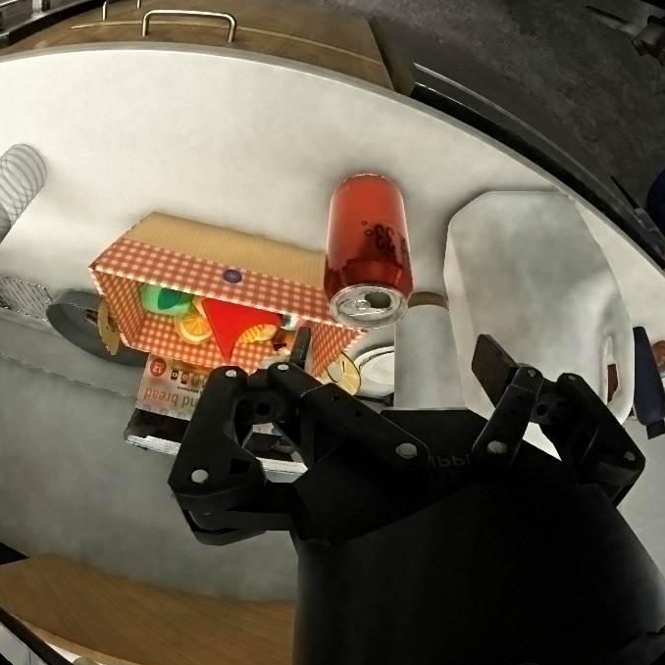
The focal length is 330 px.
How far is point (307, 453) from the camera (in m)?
0.104
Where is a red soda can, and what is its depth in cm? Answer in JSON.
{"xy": [368, 247], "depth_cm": 21.0}
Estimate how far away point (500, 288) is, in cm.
21.7
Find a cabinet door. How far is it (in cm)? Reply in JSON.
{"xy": [346, 26], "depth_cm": 44.5}
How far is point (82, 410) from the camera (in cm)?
54.4
